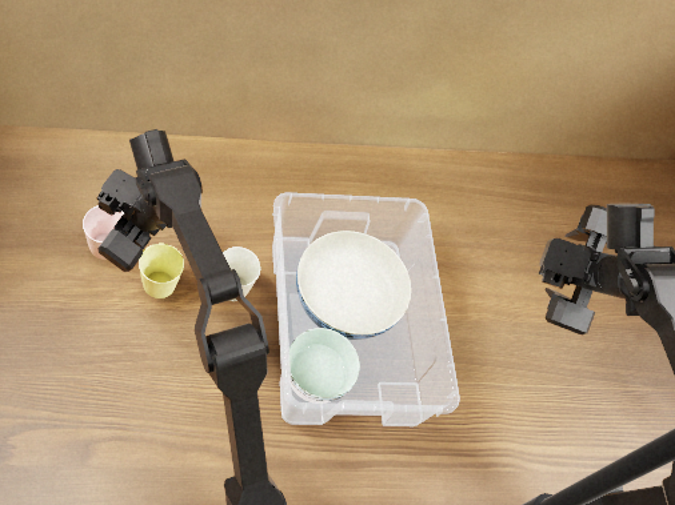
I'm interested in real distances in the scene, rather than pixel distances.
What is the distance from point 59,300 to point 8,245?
0.143 meters

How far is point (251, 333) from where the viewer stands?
1089 millimetres

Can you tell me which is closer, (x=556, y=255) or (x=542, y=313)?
(x=556, y=255)

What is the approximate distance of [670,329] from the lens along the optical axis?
1121 mm

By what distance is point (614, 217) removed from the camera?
3.946 feet

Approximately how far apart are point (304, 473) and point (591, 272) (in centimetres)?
54.4

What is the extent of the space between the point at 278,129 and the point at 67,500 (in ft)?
2.589

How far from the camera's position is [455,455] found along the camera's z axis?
1483 mm

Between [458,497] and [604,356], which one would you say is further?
[604,356]

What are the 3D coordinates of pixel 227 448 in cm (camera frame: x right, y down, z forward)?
(-18.0, 31.6, 139.5)

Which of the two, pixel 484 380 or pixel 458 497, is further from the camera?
pixel 484 380

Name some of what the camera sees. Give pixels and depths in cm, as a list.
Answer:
- yellow cup [160,284]: 141.7 cm
- cream bowl [355,285]: 155.9 cm
- mint green bowl [330,360]: 147.6 cm

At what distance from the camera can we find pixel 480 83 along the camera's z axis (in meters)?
1.613

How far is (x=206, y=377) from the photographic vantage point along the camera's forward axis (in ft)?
4.732

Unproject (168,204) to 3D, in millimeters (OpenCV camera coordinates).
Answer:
(-229, -65, 1140)

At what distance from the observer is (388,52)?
1509 millimetres

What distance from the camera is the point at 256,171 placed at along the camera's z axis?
1667 millimetres

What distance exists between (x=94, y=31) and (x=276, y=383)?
2.212ft
